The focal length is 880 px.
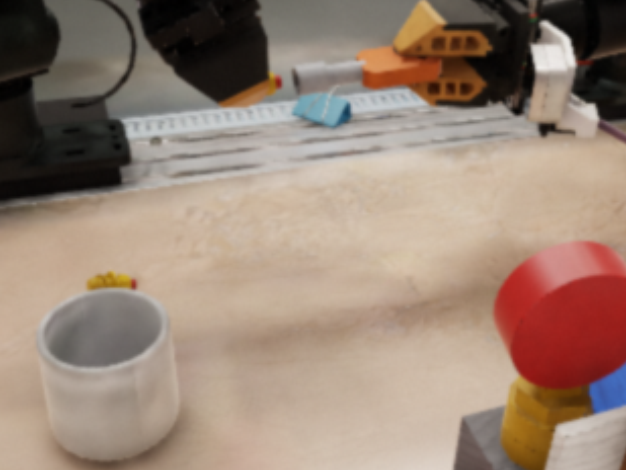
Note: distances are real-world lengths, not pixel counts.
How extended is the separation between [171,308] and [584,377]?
15.95 inches

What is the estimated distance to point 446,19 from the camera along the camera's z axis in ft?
1.964

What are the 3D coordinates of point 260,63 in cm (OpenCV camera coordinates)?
(-3.2, -10.6, 54.8)

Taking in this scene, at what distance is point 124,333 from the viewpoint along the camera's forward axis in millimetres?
562

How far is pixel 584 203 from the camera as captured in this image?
0.767 m

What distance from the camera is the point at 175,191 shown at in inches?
30.28

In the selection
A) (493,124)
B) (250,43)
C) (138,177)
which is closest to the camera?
(250,43)

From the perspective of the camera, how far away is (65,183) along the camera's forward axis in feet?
2.519

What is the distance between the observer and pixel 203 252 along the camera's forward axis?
699mm

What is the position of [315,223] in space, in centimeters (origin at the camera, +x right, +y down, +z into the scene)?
(0.2, -0.9, 73.4)

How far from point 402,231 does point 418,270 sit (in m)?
0.052

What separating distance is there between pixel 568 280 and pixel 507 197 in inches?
20.61

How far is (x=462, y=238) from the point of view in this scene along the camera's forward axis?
721mm

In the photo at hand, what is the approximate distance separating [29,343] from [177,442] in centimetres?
13.9

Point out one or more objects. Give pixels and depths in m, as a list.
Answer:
- red gauge (580,315): 0.268 m
- blue binder clip (331,116): 0.871 m
- light grey cup (136,398): 0.506 m

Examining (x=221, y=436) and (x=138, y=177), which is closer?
(x=221, y=436)

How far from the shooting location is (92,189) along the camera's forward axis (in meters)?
0.770
